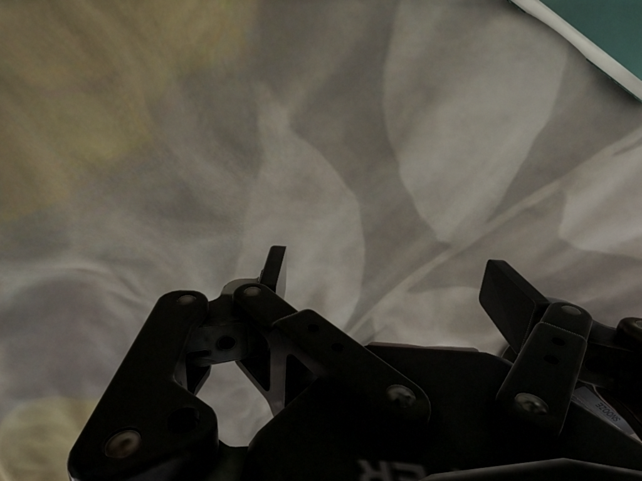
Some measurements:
Relative to the camera, the surface at (468,293) sits at a depth of 22.4 centimeters.
The distance between the lens and the surface at (209,293) is 22.1 centimeters.
The depth of the surface at (125,450) is 6.2 centimeters.
The photo places the surface at (632,250) at a depth of 22.3 centimeters.
In this photo, of the surface at (587,242) and the surface at (161,34), the more distant one is the surface at (587,242).
Looking through the camera, the surface at (449,222) is about 20.3 centimeters away.
